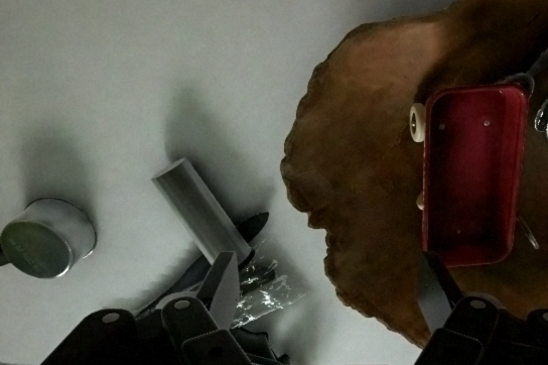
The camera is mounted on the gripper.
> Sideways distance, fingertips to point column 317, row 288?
Left by 6mm
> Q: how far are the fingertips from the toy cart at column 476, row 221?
115mm
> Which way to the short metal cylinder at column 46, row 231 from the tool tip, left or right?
Left
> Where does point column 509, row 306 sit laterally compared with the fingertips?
Right by 123mm
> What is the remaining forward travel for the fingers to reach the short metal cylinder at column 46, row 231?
102mm
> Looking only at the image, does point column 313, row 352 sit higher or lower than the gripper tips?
Lower
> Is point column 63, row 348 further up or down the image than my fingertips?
Down
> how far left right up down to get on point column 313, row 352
Left by 10mm; down by 160mm
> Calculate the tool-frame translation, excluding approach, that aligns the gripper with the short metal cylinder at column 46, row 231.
Left by 187mm; down by 29mm
